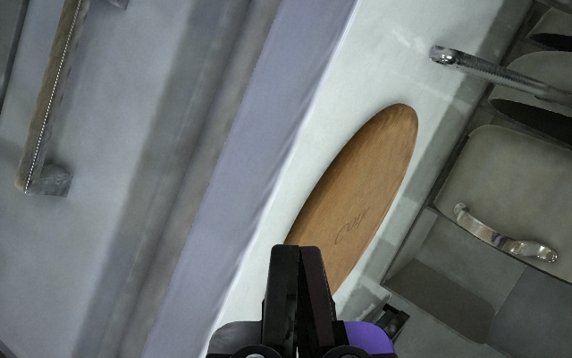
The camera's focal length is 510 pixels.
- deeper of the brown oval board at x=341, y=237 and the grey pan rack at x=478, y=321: the grey pan rack
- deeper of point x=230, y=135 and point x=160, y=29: point x=160, y=29
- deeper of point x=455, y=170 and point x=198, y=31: point x=455, y=170
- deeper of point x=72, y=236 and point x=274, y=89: point x=72, y=236
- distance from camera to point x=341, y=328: 11.3 centimetres
